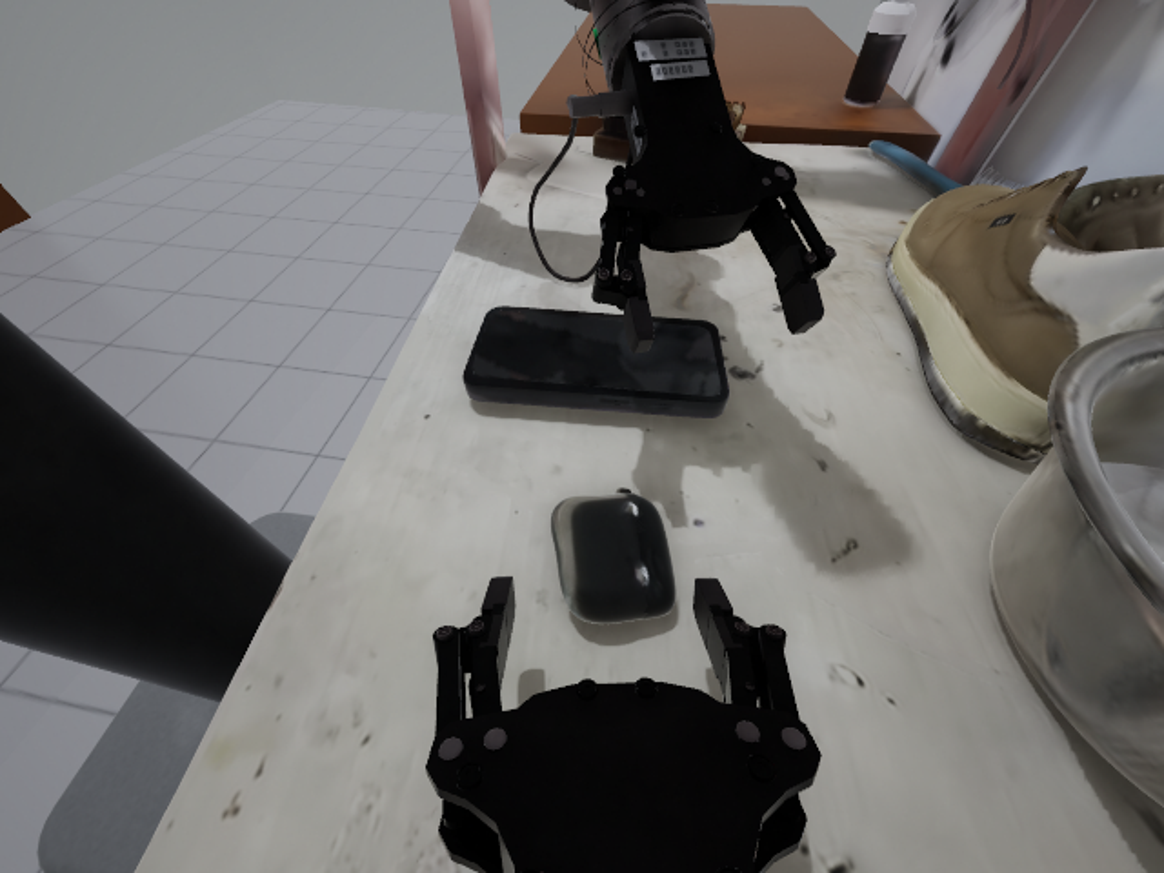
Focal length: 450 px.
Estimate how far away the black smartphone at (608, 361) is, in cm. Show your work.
Actual size ≈ 16.1 cm
Edges: (471, 352), (725, 370)
Apparent size = √((725 - 471)² + (370 - 352)²) = 255 px
Distance = focal length · actual size / apparent size = 450 · 16.1 / 255 = 28.4 cm
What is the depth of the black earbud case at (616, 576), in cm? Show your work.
Actual size ≈ 5.8 cm
Edges: (602, 494), (624, 621)
Apparent size = √((624 - 602)² + (621 - 494)²) = 129 px
Distance = focal length · actual size / apparent size = 450 · 5.8 / 129 = 20.2 cm
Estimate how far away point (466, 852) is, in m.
0.105
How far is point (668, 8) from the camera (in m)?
0.208
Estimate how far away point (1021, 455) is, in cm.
25.3
